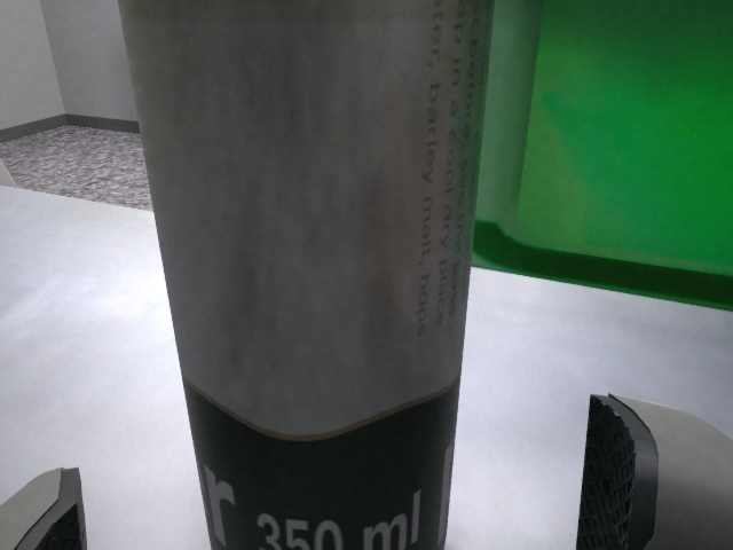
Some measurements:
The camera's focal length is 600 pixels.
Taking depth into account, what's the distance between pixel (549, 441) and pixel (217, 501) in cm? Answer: They're about 10.8 cm apart.
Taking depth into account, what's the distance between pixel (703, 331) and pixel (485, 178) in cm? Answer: They're about 29.1 cm apart.
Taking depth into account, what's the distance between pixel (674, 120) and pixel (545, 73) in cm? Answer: They're about 10.5 cm apart.
